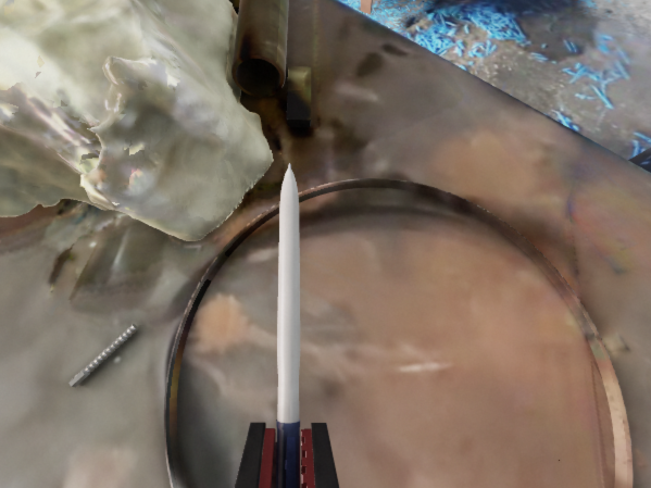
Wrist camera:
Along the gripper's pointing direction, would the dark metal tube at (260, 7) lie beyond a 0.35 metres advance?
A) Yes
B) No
B
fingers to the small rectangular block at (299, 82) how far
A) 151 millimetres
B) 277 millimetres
B
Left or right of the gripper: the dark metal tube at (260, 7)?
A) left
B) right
A
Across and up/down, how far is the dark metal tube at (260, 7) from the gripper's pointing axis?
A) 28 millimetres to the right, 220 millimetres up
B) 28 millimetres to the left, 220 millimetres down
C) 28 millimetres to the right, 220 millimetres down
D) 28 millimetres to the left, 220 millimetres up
D
